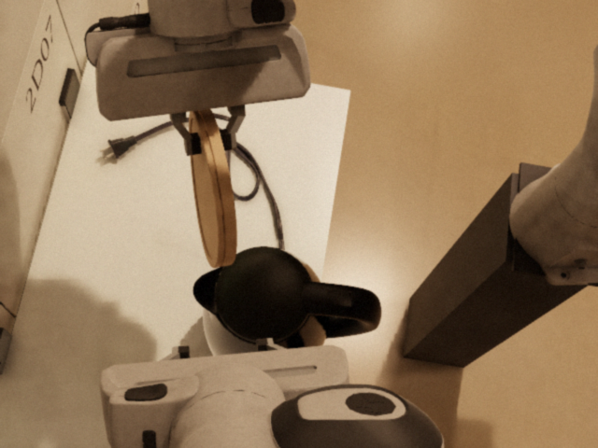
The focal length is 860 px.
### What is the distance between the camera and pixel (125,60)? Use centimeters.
77

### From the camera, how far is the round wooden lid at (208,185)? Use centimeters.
82

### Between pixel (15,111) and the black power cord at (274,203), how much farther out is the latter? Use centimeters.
19

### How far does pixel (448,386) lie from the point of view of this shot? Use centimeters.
194

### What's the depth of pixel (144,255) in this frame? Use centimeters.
119

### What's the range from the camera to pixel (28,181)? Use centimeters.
113

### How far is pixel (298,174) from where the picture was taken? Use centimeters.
125

